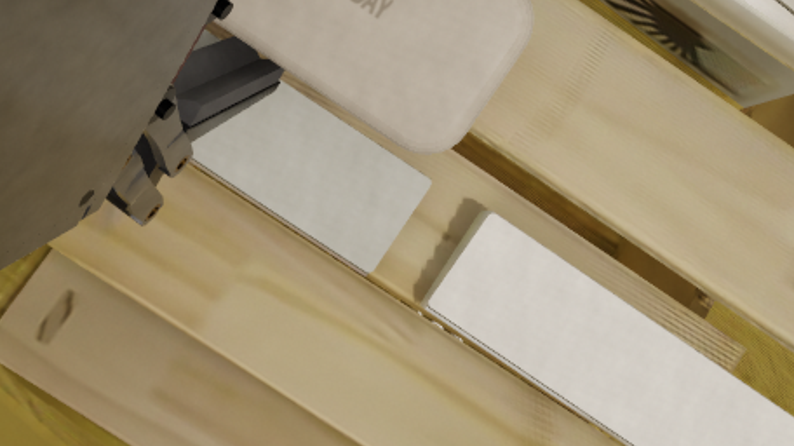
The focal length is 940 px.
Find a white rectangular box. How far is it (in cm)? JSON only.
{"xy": [686, 427], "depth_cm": 39.0}
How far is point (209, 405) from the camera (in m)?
0.504
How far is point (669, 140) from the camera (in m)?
0.374
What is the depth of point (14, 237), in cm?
17.9
